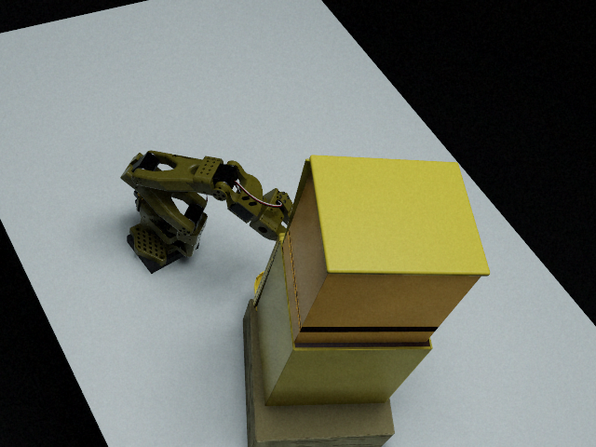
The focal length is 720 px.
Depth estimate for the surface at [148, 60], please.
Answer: Looks like 1.528 m.
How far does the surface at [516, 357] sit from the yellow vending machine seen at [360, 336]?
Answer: 0.503 m or so.
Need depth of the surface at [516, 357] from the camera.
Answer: About 1.311 m.
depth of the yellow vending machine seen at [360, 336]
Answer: It's roughly 0.929 m from the lens.
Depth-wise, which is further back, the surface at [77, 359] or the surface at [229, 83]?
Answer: Farther: the surface at [229, 83]
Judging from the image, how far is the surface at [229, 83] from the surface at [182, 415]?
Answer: About 0.734 m apart.
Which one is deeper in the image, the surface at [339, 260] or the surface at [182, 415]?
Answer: The surface at [182, 415] is more distant.
